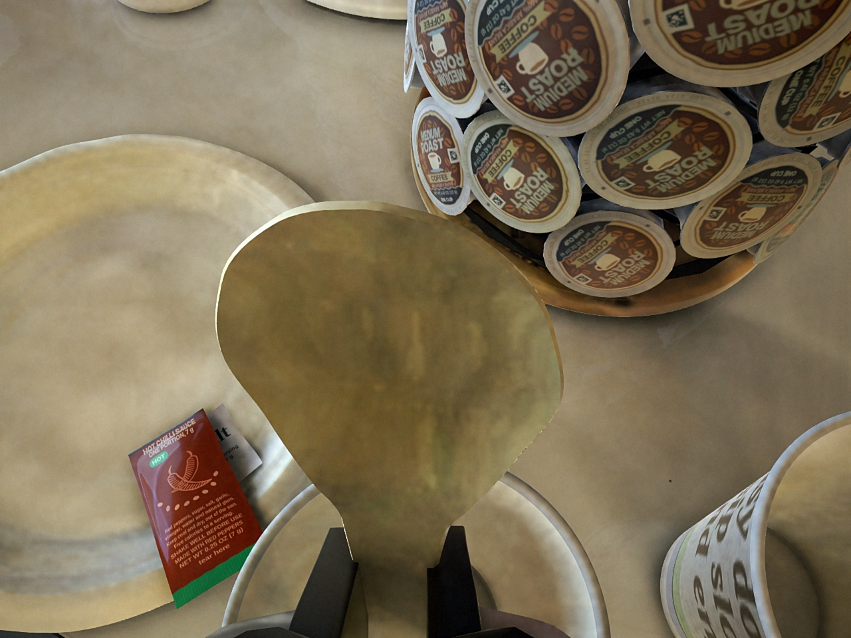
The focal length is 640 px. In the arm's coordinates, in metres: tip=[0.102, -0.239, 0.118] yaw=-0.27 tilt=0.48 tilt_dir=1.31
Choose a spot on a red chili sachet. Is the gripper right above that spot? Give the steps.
Red chili sachet: pixel (208, 534)
Where the gripper would land: (415, 595)
Error right in the image ≈ -0.077 m
Error up in the image ≈ 0.020 m
Image right, in the arm's axes = (cos(yaw), sin(yaw)) = (cos(-0.27), sin(-0.27)) = (0.964, -0.267)
Image up, in the arm's axes = (-sin(yaw), cos(yaw)) = (0.267, 0.964)
Move = error right × image right + error up × image up = -0.077 × (0.964, -0.267) + 0.020 × (0.267, 0.964) = (-0.069, 0.040) m
Goal = tip + move = (0.102, -0.239) + (-0.069, 0.040) = (0.033, -0.199) m
Length of the move = √((-0.069)² + 0.040²) = 0.080 m
Lined up (within 0.02 m)? 0.080 ≥ 0.02, so no
